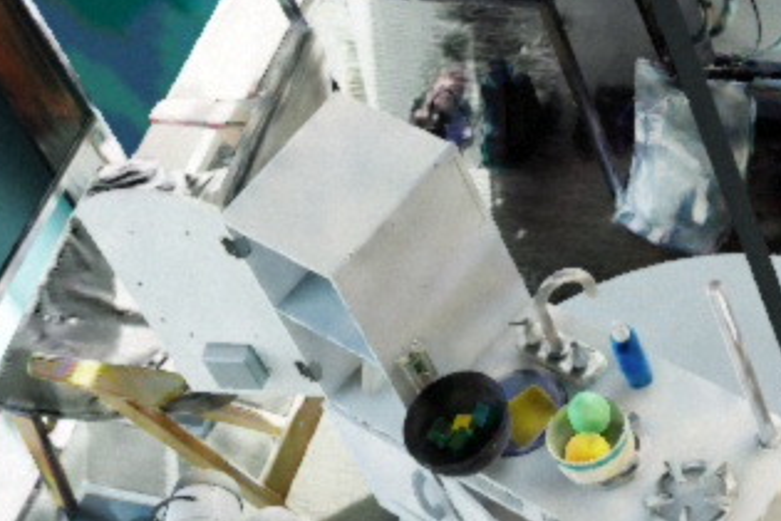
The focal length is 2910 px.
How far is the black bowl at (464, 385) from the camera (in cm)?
439.1
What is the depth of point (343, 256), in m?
4.241
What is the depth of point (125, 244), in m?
4.527
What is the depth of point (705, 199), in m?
6.092
